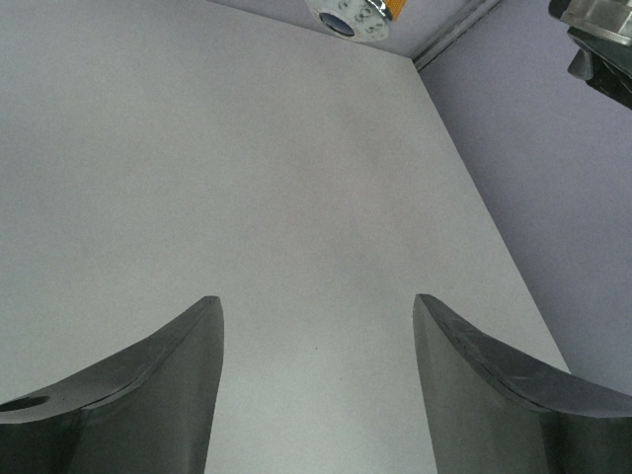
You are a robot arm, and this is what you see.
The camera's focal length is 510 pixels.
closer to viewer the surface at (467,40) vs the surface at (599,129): the surface at (599,129)
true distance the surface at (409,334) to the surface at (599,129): 45 cm
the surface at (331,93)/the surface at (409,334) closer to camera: the surface at (409,334)
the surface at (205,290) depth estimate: 42 cm
